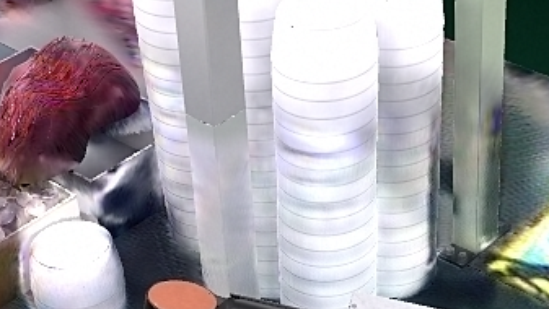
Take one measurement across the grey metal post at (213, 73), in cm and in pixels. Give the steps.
Actual span ~ 5.8 cm
Opposite edges: (181, 76), (242, 72)
Apparent span = sqrt((242 - 181)**2 + (76 - 72)**2) = 61 px
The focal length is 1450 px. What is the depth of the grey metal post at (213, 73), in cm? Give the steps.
Distance = focal length * actual span / apparent span = 1450 * 5.8 / 61 = 137.9 cm
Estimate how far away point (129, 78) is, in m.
2.015
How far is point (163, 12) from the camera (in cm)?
168.0
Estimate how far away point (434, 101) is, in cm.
165.7
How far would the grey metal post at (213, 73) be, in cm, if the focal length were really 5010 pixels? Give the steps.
Distance = focal length * actual span / apparent span = 5010 * 5.8 / 61 = 476.4 cm
